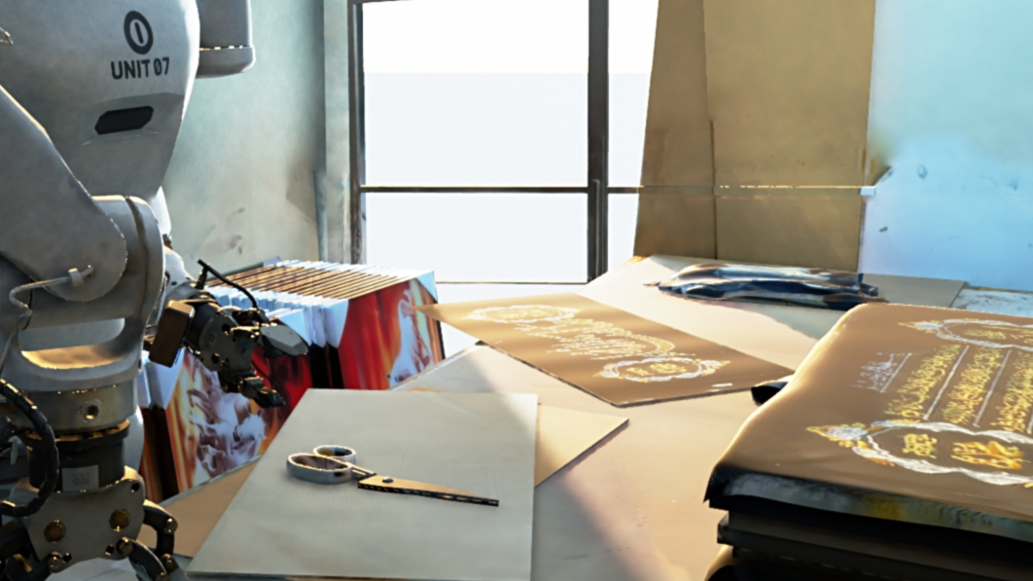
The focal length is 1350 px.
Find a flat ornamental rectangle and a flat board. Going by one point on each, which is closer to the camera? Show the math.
Flat ornamental rectangle: pixel (623, 372), depth ≈ 168.7 cm
Flat board: pixel (490, 541), depth ≈ 112.1 cm
Depths: 112.1 < 168.7
Answer: flat board
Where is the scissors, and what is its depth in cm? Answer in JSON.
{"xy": [343, 468], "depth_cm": 127.2}
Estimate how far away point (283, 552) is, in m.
1.096
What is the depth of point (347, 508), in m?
1.196
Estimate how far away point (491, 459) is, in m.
1.333
